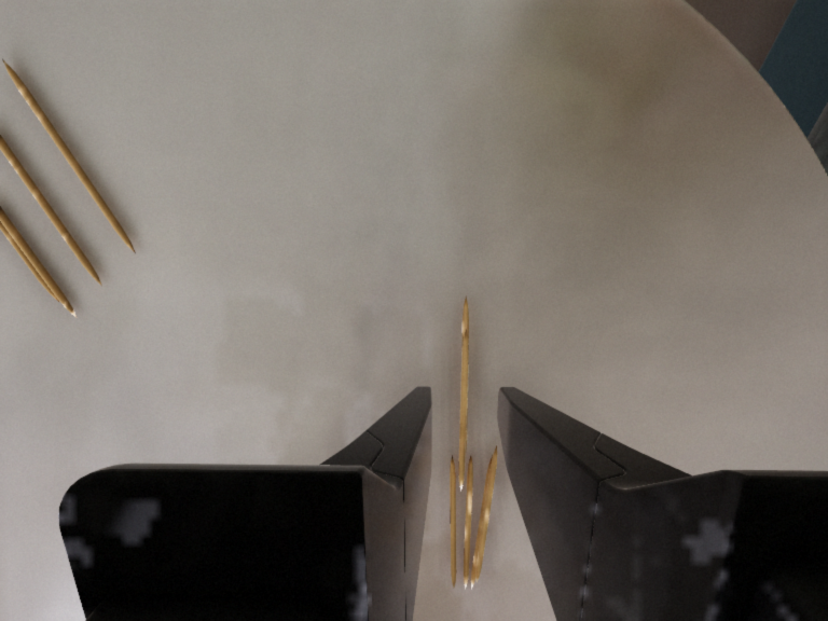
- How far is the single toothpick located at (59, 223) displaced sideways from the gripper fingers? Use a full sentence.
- Compared with the fingertips, the single toothpick located at (59, 223) sits off to the side by 5.0 inches left.
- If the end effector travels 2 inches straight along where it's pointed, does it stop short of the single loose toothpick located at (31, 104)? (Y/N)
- N
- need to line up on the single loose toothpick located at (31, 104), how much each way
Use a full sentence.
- To line the gripper up with the single loose toothpick located at (31, 104), it should move 5.0 inches left and 3.2 inches up.
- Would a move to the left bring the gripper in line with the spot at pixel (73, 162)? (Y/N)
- Y
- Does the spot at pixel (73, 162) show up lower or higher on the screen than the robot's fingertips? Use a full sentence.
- In the photo, the spot at pixel (73, 162) appears higher than the robot's fingertips.
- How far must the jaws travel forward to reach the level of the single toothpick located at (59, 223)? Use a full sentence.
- Along the gripper's pointing direction, the single toothpick located at (59, 223) lies ahead of the fingertips by 1.0 inches.
